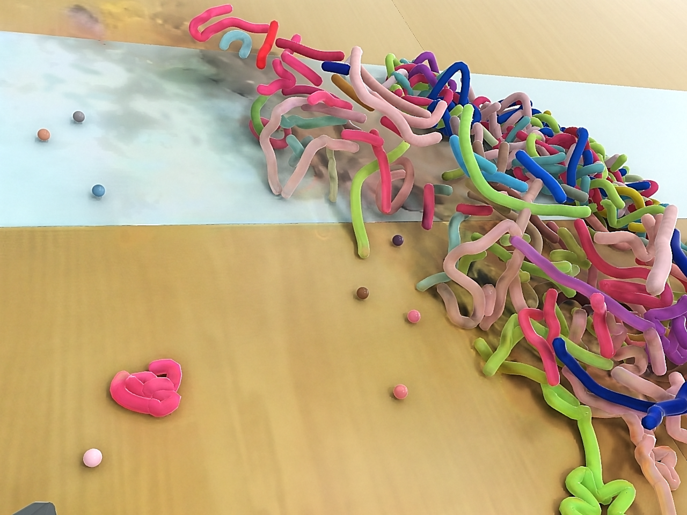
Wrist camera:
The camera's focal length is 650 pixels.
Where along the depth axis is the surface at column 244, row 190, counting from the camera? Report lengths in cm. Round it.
41 cm

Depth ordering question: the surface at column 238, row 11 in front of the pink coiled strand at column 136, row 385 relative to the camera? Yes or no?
No

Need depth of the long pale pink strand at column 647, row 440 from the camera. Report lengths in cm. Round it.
33 cm

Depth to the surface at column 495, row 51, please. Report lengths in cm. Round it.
64 cm

